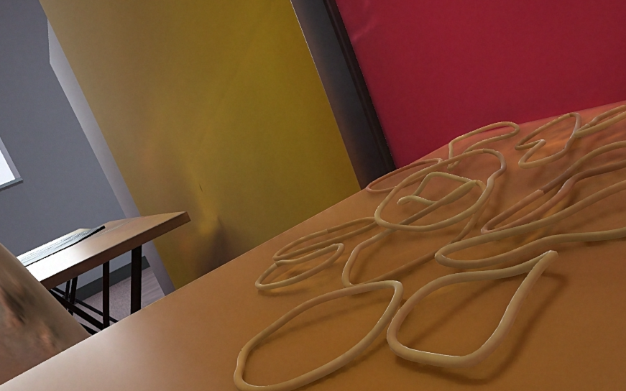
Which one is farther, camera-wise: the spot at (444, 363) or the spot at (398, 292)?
spot at (398, 292)

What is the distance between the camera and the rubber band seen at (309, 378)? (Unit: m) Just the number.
0.093

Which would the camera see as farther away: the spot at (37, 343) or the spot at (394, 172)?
spot at (37, 343)

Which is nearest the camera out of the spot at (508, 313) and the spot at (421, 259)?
spot at (508, 313)

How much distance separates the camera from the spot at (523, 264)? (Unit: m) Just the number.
0.098

